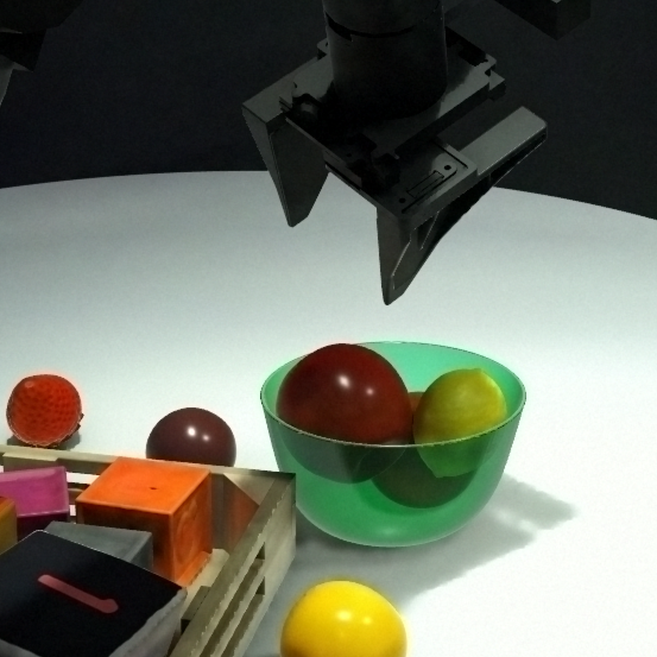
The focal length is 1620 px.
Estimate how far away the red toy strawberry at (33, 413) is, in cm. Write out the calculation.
Real size ≈ 4.6 cm
Edges: (6, 419), (80, 403)
Apparent size = √((80 - 6)² + (419 - 403)²) = 76 px
Distance from the camera = focal length × real size / apparent size = 1620 × 4.6 / 76 = 98.1 cm
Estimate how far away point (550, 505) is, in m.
0.990
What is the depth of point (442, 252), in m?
1.438
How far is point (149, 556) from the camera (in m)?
0.817
